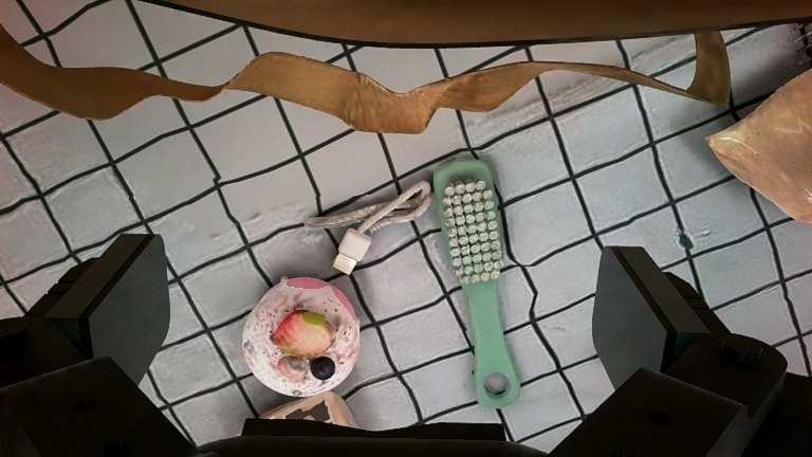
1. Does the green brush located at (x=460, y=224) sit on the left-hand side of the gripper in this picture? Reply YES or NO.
NO
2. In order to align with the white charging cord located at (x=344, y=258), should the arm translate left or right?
I'm going with left.
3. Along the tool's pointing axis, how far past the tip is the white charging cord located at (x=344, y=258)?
About 26.2 cm along the axis.
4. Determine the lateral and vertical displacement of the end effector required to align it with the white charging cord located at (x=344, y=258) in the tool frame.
Go 2.9 cm left and 11.1 cm down.
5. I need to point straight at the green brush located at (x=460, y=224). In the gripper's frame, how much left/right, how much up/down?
Shift 3.8 cm right and 8.8 cm down.
